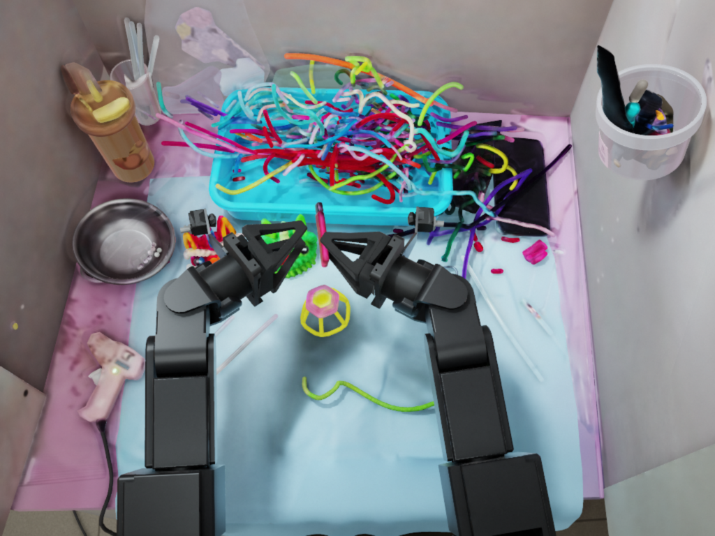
> What is the depth value of the long black pipe cleaner at pixel (535, 176), in cm? Digits only.
110.6
> What is the depth value of the red bar at pixel (320, 220), in cm? Digits only.
89.3
> What is the depth value of the pink glue gun at pixel (130, 366), in cm? Digits only.
98.1
